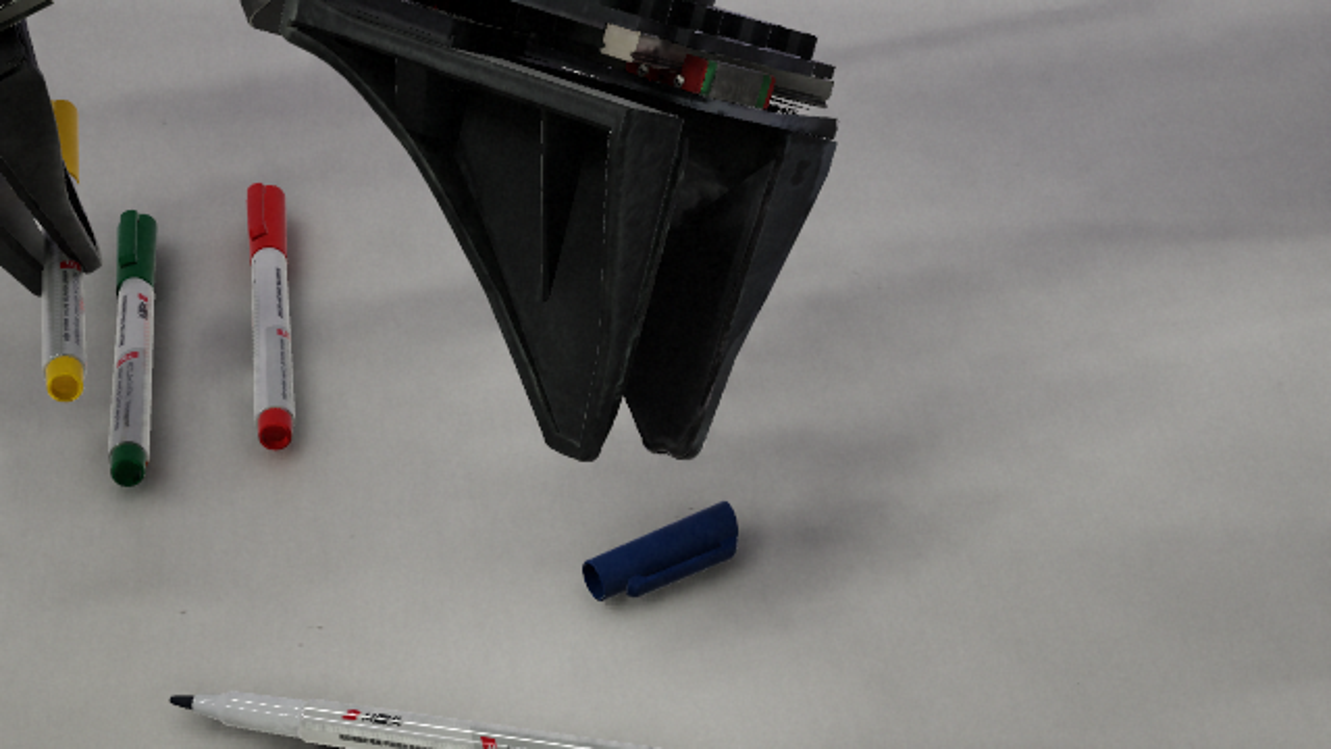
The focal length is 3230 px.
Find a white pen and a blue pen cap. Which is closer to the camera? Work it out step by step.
White pen: pixel (138, 304), depth ~ 92.6 cm
Blue pen cap: pixel (633, 560), depth ~ 79.3 cm
Compare the depths: 79.3 < 92.6
Closer: blue pen cap
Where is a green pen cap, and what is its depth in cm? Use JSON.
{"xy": [140, 256], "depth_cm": 94.9}
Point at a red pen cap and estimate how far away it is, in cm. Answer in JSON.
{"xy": [267, 234], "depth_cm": 95.5}
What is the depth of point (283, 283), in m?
0.933
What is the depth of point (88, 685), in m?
0.782
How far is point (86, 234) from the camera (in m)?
0.841
